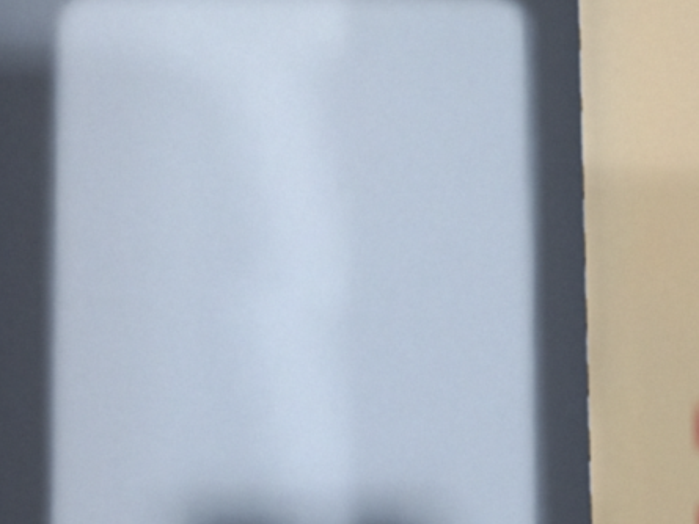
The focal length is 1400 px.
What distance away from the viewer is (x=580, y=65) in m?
0.110

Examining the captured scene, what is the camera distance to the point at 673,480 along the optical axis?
107 mm

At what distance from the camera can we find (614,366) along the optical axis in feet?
0.354

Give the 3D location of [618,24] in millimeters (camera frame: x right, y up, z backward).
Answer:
(21, 19, -111)

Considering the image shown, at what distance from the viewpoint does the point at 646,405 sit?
10.8 centimetres

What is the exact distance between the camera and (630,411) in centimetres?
10.8

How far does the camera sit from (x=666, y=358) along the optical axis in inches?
4.26

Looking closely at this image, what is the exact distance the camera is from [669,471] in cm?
10.7

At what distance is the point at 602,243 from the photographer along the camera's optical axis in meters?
0.109

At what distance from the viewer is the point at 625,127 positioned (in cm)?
11.0
